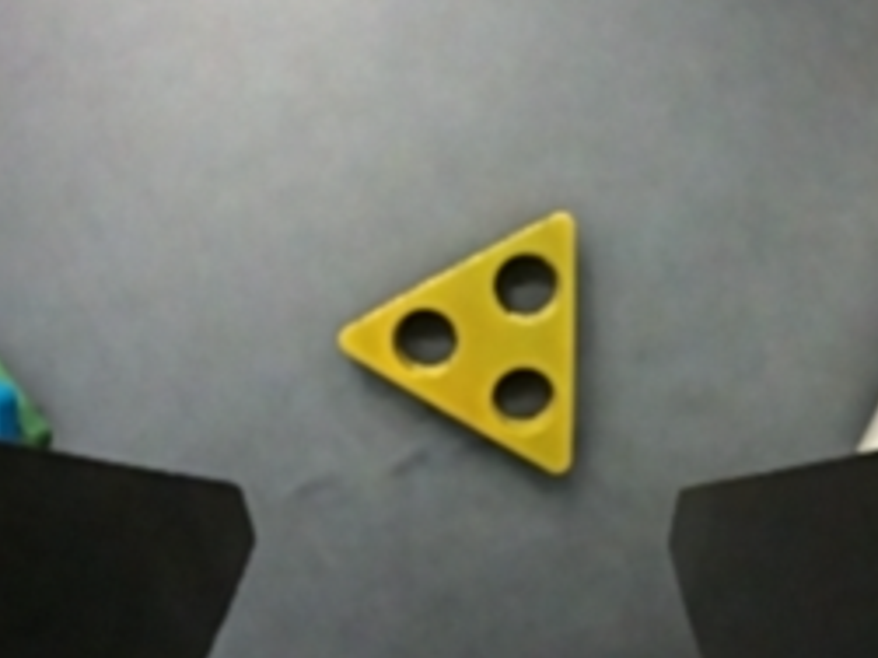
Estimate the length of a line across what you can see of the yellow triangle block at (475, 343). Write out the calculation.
Physical size ≈ 4.4 cm
Endpoints: (339, 343), (573, 343)
Size in the image = 573 − 339 = 234 px
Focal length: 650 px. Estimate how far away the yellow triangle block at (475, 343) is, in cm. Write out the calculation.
Depth = focal length × physical size / size in the image = 650 × 4.4 / 234 = 12.2 cm
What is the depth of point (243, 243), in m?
0.126
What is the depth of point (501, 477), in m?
0.135
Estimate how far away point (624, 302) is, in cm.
12.9
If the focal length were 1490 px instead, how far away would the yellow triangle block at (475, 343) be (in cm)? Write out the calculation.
Depth = focal length × physical size / size in the image = 1490 × 4.4 / 234 = 28.0 cm
